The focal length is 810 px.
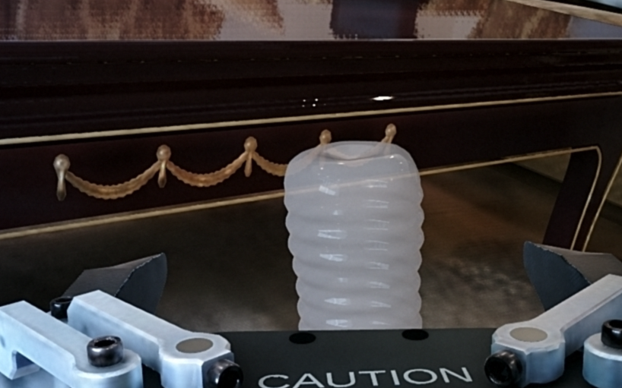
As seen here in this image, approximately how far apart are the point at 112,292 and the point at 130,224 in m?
1.484

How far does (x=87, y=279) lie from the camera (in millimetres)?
184

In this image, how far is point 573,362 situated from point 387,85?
938mm

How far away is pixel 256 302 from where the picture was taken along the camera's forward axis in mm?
1381

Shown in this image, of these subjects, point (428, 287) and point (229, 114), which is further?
point (428, 287)

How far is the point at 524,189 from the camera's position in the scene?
84.58 inches

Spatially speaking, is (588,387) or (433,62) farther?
(433,62)

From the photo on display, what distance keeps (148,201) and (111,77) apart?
15.6 centimetres

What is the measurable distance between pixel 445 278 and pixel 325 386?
4.823 ft

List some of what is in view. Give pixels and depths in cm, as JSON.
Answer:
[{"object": "translucent plastic bottle", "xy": [361, 285], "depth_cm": 31.0}]

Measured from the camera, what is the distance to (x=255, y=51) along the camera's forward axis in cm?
85.2

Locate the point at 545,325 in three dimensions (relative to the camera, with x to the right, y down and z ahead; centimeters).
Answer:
(3.8, 2.1, 12.8)

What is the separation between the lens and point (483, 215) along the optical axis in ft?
6.309

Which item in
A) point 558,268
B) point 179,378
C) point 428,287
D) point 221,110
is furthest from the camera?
point 428,287

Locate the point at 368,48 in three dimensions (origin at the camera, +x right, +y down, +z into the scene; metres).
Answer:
(0.068, -0.171, 0.948)

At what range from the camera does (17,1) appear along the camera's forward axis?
0.889 metres

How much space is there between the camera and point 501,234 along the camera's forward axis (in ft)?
5.972

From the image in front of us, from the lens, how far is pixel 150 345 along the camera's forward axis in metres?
0.130
